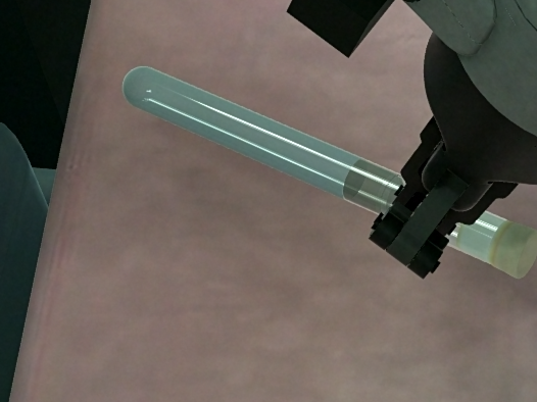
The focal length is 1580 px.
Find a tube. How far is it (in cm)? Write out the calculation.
Position in the image: (272, 139)
Edges: (252, 159), (270, 118)
Apparent size = sqrt((270 - 252)^2 + (159 - 118)^2) = 45 px
True size: about 1.9 cm
Distance from the camera = focal length * true size / apparent size = 1580 * 1.9 / 45 = 66.7 cm
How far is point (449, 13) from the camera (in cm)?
47.6
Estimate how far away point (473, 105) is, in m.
0.509
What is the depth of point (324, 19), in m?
0.502
